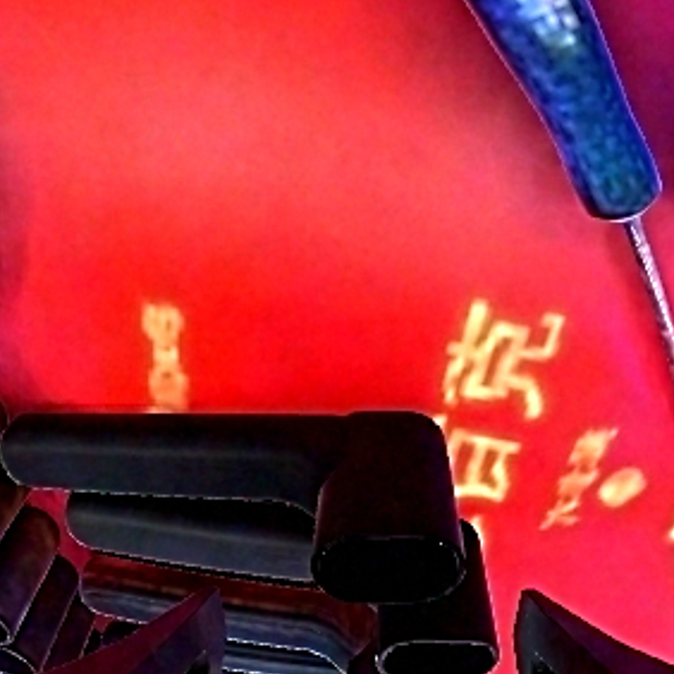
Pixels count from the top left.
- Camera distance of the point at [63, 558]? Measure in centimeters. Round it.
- Close to 18 cm.
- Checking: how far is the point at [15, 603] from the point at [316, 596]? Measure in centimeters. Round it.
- 10 cm
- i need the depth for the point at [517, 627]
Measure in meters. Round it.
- It's about 0.10 m away.
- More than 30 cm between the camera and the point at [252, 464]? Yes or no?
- no
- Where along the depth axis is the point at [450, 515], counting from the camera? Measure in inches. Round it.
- Approximately 4 in.
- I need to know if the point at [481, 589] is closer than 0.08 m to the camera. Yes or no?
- no
